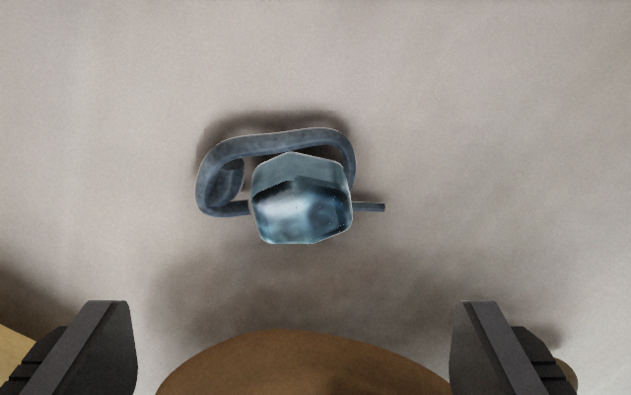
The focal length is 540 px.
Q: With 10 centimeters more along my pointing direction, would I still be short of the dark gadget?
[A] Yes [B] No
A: B
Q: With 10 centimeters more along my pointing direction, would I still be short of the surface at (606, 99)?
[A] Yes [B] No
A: B
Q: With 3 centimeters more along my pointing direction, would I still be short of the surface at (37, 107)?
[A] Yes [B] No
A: A
